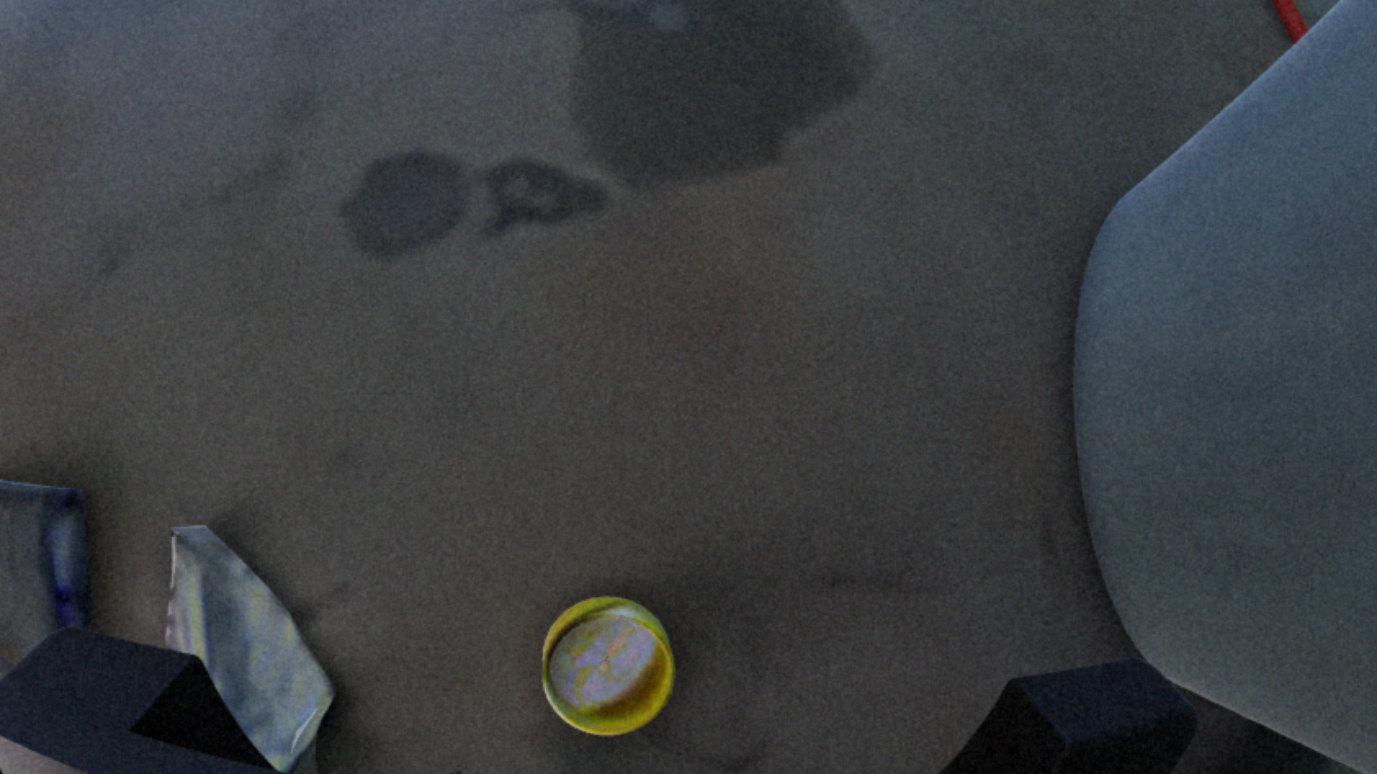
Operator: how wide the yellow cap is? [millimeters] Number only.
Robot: 36
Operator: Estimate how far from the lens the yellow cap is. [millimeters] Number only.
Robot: 183
